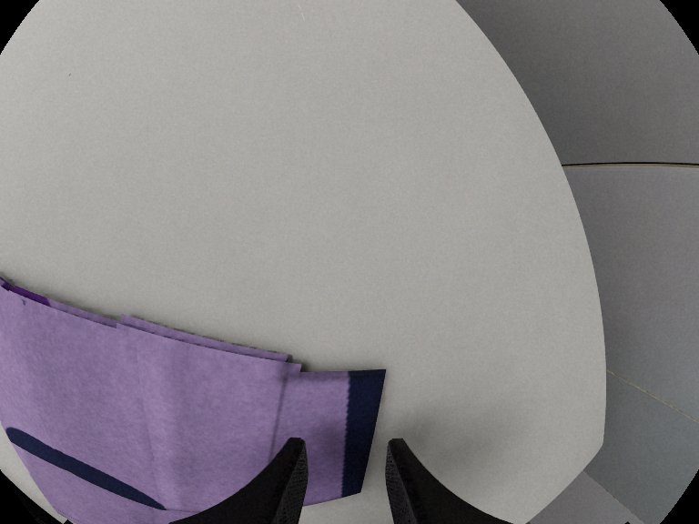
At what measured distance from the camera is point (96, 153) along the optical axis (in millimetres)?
78

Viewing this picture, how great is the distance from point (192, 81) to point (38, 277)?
123 millimetres

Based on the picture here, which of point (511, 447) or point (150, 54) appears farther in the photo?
point (511, 447)

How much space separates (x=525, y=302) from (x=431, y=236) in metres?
0.081

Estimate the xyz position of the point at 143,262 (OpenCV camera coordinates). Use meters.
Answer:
(-0.084, 0.000, 0.093)

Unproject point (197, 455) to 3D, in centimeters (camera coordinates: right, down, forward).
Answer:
(-7.8, 9.9, 10.5)

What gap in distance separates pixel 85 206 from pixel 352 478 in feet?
0.666

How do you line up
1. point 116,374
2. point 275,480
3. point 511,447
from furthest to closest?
point 511,447, point 116,374, point 275,480

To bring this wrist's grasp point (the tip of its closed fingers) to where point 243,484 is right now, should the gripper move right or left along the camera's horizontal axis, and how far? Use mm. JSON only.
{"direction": "left", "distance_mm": 59}

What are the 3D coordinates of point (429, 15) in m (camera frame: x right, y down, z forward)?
(0.040, -0.124, 0.098)

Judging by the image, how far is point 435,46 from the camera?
0.102m

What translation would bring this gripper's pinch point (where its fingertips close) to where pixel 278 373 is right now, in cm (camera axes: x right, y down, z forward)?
(-2.8, -3.6, 1.0)

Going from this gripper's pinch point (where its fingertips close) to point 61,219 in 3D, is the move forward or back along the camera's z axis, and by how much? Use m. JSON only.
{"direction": "back", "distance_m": 0.019}

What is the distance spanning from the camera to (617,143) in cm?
17.4

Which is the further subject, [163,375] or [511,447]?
[511,447]

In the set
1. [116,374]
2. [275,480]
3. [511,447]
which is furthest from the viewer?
[511,447]

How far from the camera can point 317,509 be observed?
14.5cm

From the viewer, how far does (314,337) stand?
0.117 m

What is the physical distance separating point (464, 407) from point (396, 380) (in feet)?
0.200

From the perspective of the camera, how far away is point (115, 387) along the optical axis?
0.086 m

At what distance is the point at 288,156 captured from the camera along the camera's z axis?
0.100m

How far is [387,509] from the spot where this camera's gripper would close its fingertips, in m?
0.139

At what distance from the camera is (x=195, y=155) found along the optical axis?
0.298 ft

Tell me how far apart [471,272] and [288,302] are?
0.088 meters

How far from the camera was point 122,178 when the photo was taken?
0.084 meters

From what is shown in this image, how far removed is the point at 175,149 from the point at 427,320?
13.3cm

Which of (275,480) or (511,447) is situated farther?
(511,447)
